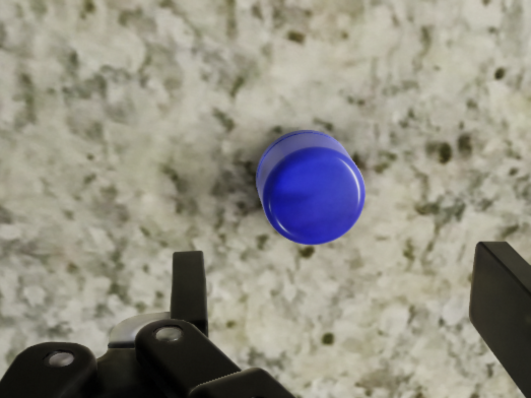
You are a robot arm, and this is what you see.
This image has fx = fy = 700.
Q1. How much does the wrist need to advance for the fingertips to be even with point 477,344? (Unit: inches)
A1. about 2.0 inches

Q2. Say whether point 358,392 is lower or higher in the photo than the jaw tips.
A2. lower

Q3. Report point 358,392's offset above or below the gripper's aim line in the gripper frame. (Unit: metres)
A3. down: 0.070 metres

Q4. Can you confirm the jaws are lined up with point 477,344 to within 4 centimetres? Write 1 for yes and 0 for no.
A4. 0

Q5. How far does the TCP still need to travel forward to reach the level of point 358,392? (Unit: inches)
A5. about 2.1 inches

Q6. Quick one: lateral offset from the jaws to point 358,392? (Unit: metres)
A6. right: 0.023 metres

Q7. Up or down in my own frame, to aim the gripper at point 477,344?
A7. down

